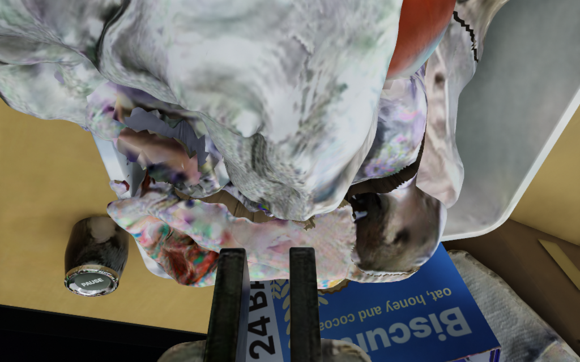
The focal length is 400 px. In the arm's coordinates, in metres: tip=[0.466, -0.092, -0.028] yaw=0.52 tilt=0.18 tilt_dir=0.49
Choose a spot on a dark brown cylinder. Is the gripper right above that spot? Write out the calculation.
Dark brown cylinder: at (101, 267)
Spot straight below the gripper: (251, 161)
Gap right in the picture ≈ -0.163 m
Gap up in the picture ≈ -0.266 m
Picture right, in the arm's axes = (cos(yaw), sin(yaw)) = (cos(0.52), sin(0.52)) = (0.868, 0.497)
Picture up, in the arm's axes = (-sin(yaw), cos(yaw)) = (-0.497, 0.868)
Move = gap right × picture right + gap up × picture up = -0.163 × (0.868, 0.497) + (-0.266) × (-0.497, 0.868) = (-0.009, -0.312) m
New position = tip + move = (0.466, -0.092) + (-0.009, -0.312) = (0.457, -0.404) m
Length of the move = √((-0.009)² + (-0.312)²) = 0.312 m
Lined up (within 0.02 m)? 0.312 ≥ 0.02, so no
